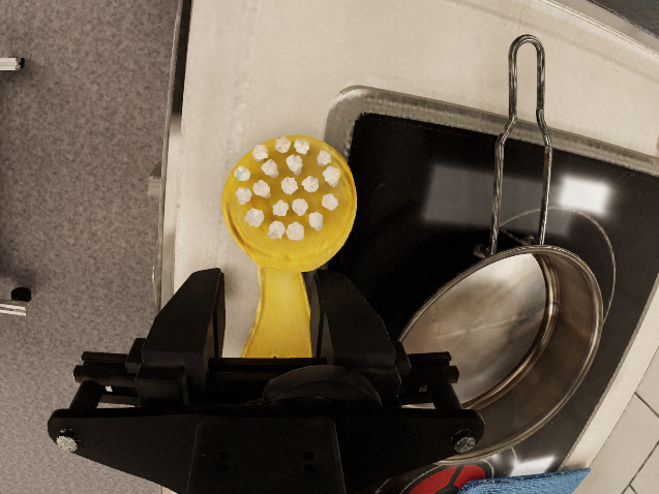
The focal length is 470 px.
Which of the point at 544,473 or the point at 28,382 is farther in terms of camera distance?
the point at 28,382

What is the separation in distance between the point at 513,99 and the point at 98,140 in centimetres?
74.5

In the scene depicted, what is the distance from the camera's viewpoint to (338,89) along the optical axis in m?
0.142

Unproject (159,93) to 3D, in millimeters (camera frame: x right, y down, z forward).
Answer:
(-274, -253, 702)

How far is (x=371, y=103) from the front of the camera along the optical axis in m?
0.142

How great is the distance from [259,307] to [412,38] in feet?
0.341

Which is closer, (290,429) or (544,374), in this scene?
(290,429)

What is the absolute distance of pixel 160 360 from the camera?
10.3cm

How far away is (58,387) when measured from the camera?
87.7cm

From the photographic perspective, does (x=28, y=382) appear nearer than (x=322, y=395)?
No

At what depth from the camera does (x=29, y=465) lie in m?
0.954

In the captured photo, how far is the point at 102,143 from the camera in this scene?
27.98 inches

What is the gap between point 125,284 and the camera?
0.819 m

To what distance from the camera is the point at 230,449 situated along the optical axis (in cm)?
8.2

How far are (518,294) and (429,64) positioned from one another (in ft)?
0.327

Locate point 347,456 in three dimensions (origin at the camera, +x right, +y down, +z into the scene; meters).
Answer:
(0.005, 0.047, 0.099)

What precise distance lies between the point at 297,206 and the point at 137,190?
0.713 metres
